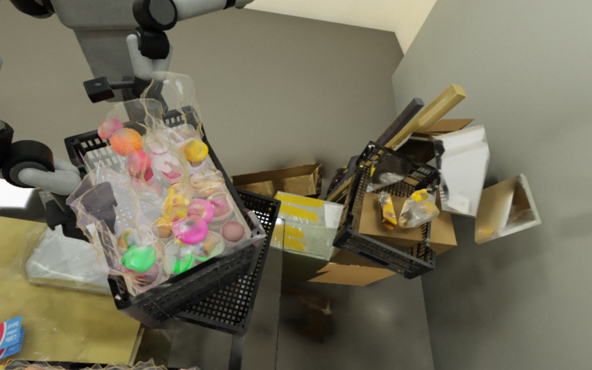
| the spot at pixel 427,313 z-depth | 1.803 meters |
| depth at the black crate @ 121,296 | 0.492 meters |
| depth reading for the black crates @ 241,333 | 0.775 meters |
| the spot at pixel 586,288 depth from viewpoint | 1.015 meters |
| the spot at pixel 424,275 vs the plastic bag @ 153,228 farther | the spot at pixel 424,275 |
| depth separation the spot at pixel 93,347 to the spot at pixel 570,291 | 0.286 meters |
| the spot at pixel 184,314 depth estimate | 0.738 meters |
